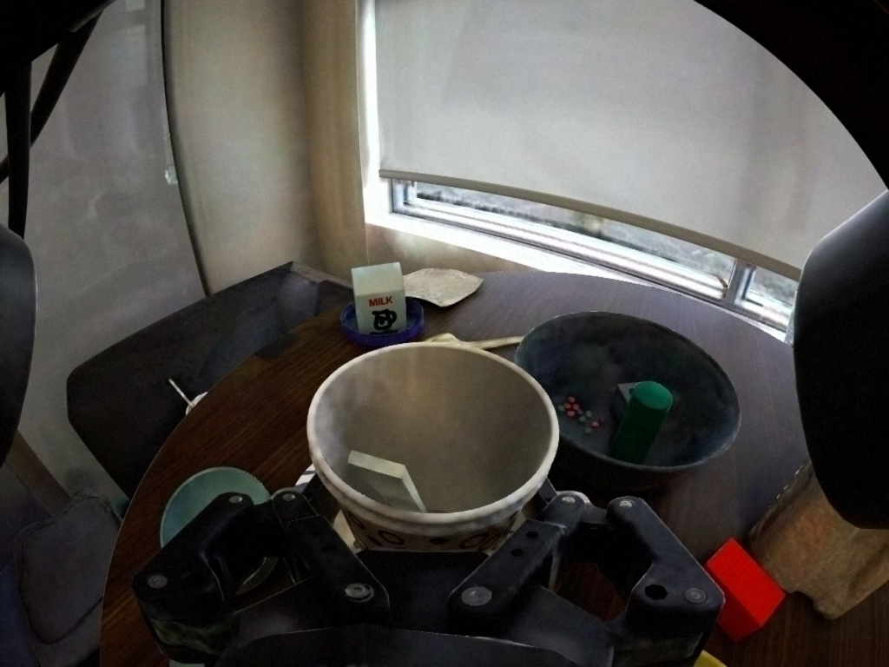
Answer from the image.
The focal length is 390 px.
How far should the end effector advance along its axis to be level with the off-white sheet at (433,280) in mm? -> About 366 mm
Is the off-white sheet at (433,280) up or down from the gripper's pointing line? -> Up
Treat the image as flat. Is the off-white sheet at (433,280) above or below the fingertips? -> Above
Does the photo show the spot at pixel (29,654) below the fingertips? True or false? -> True
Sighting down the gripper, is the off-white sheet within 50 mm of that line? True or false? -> False
